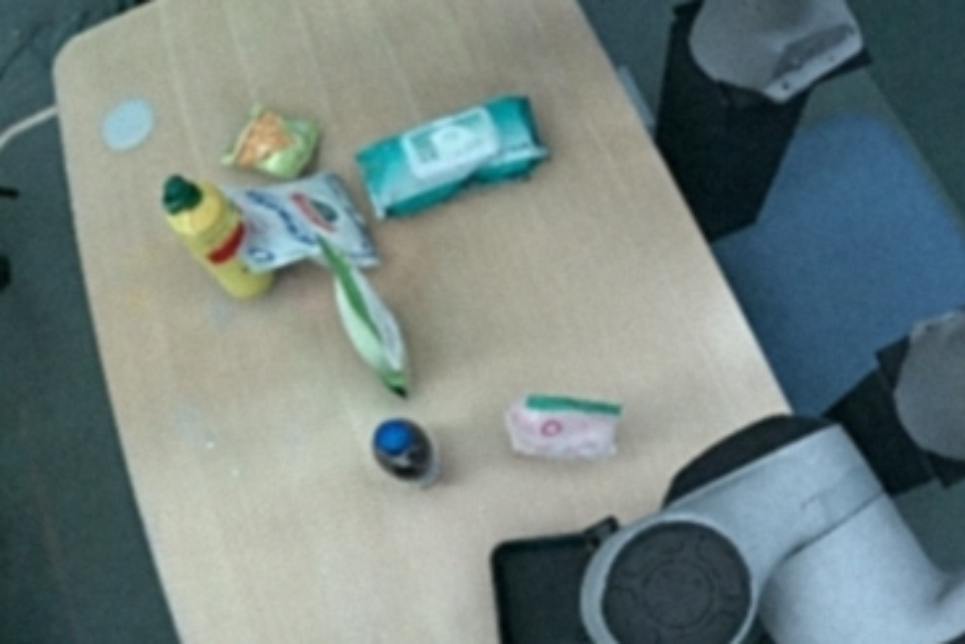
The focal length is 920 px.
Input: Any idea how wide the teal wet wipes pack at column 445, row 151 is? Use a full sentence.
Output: A grasp on the teal wet wipes pack at column 445, row 151 requires a jaw opening of about 89 mm.
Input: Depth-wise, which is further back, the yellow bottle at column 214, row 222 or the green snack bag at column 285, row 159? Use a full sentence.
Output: Comparing the yellow bottle at column 214, row 222 with the green snack bag at column 285, row 159, the object at greater depth is the green snack bag.
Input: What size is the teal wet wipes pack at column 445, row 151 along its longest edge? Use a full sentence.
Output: In real life, the teal wet wipes pack at column 445, row 151 is about 203 mm long.
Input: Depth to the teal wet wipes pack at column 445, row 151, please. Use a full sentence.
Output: The teal wet wipes pack at column 445, row 151 lies at roughly 999 mm from the camera.
